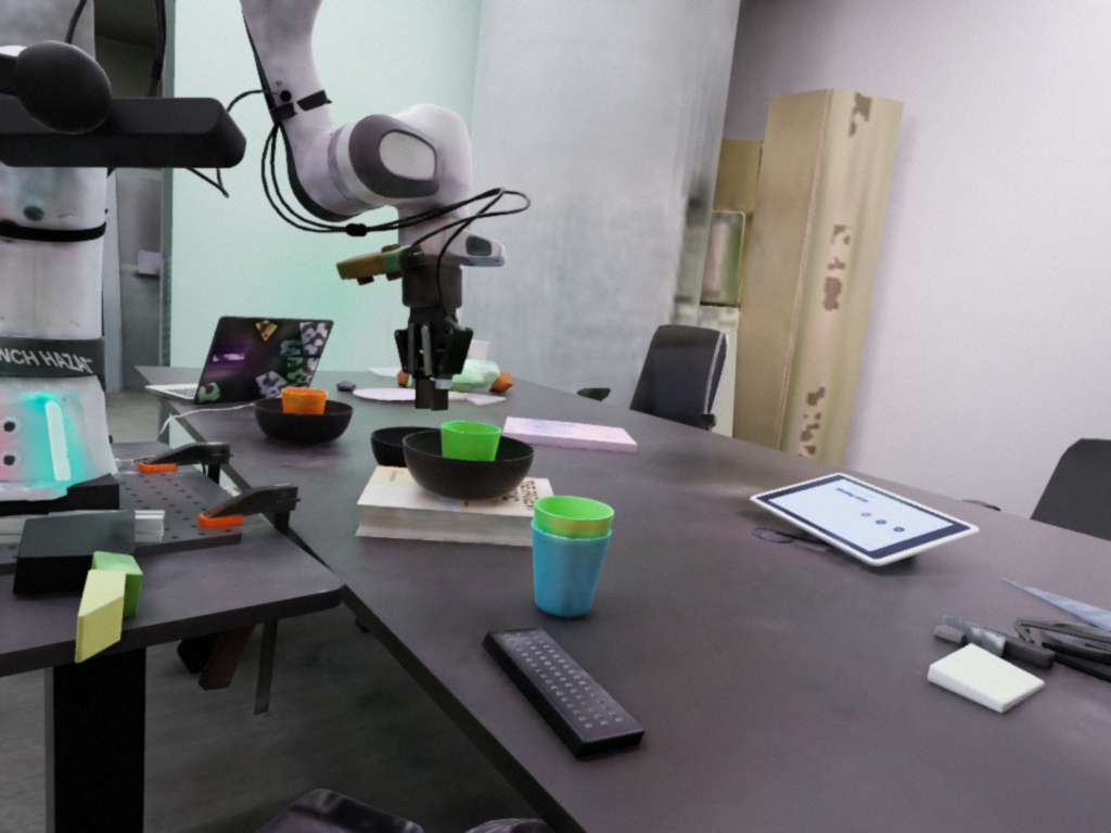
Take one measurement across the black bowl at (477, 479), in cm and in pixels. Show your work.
Real size ~ 15.3 cm
Edge pixels: (406, 462), (528, 471)
Size in pixels = sqrt((528 - 406)**2 + (471 - 462)**2) = 122 px
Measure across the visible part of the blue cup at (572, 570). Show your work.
Real size ~ 6.4 cm
Edge pixels: (533, 566), (599, 573)
Size in pixels = sqrt((599 - 533)**2 + (573 - 566)**2) = 66 px
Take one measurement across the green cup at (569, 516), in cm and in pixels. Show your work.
Real size ~ 7.5 cm
Edge pixels: (534, 512), (611, 521)
Size in pixels = sqrt((611 - 534)**2 + (521 - 512)**2) = 78 px
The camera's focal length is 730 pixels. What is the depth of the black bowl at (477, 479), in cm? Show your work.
Distance = focal length * real size / size in pixels = 730 * 15.3 / 122 = 91.5 cm
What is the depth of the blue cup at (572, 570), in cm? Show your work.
Distance = focal length * real size / size in pixels = 730 * 6.4 / 66 = 70.8 cm
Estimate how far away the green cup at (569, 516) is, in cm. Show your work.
Distance = focal length * real size / size in pixels = 730 * 7.5 / 78 = 70.2 cm
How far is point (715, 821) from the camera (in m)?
0.446
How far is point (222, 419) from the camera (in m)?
1.441
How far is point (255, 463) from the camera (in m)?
1.143
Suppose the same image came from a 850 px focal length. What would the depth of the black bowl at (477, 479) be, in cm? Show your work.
Distance = focal length * real size / size in pixels = 850 * 15.3 / 122 = 106.6 cm
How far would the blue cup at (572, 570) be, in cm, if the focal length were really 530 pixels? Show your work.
Distance = focal length * real size / size in pixels = 530 * 6.4 / 66 = 51.4 cm
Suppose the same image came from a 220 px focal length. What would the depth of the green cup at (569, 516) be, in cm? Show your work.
Distance = focal length * real size / size in pixels = 220 * 7.5 / 78 = 21.2 cm
